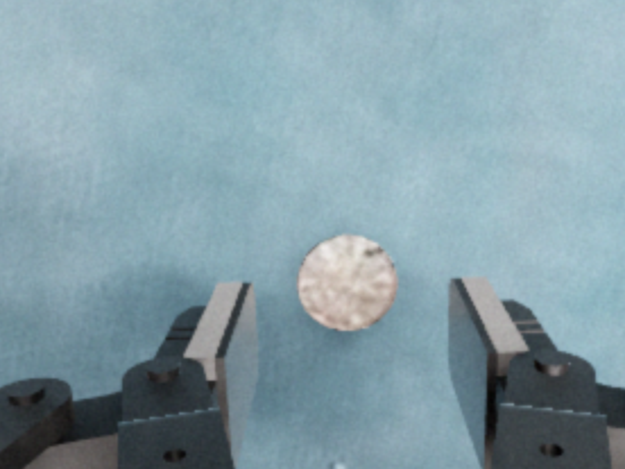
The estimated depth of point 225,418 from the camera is 12.5 cm.
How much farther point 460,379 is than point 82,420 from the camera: 3.3 cm.
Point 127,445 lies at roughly 8.7 cm from the camera.
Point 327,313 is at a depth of 19.5 cm.
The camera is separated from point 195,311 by 15.0 cm.
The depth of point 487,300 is 14.0 cm.
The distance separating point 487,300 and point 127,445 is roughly 7.5 cm.
